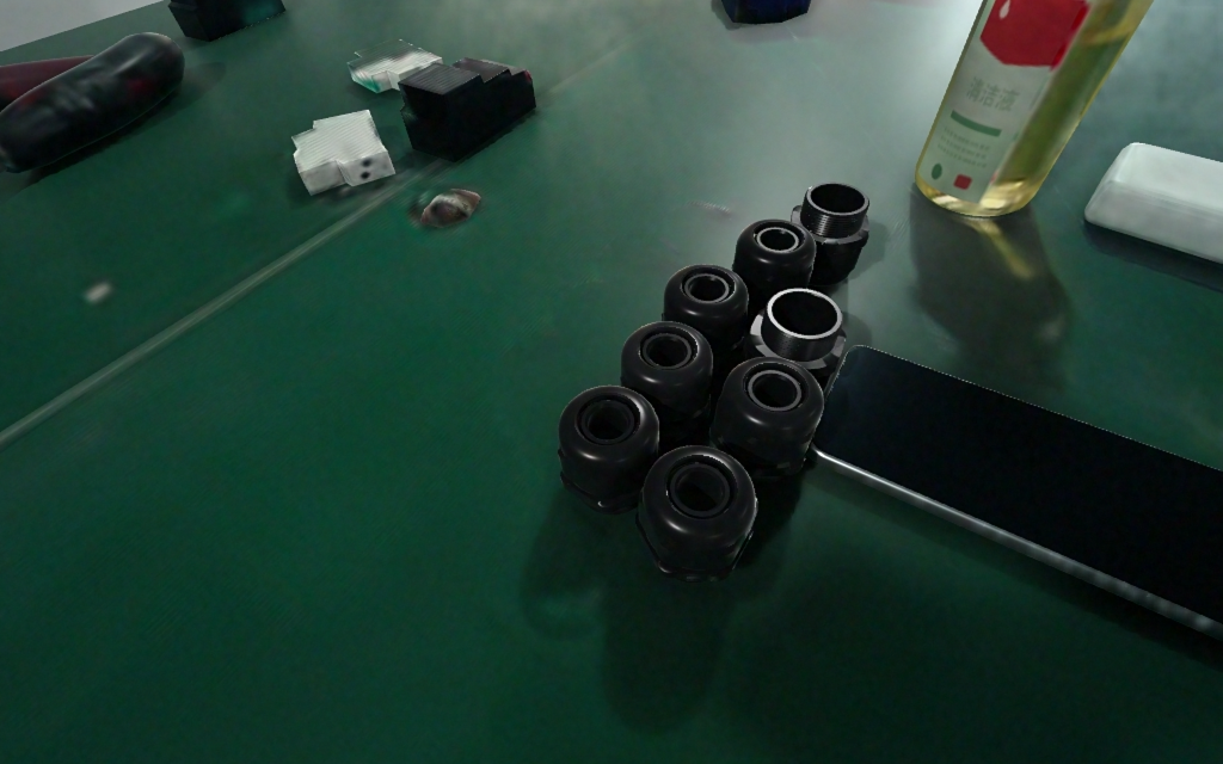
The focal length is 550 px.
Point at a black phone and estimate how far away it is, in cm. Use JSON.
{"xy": [1163, 500], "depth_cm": 21.4}
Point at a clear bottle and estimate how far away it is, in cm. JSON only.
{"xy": [1006, 152], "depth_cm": 31.2}
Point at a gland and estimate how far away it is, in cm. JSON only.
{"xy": [788, 314], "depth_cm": 25.4}
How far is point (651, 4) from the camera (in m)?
0.624
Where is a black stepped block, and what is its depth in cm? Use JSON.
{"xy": [447, 105], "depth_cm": 39.1}
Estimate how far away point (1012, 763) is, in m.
0.173
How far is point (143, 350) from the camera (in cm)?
30.6
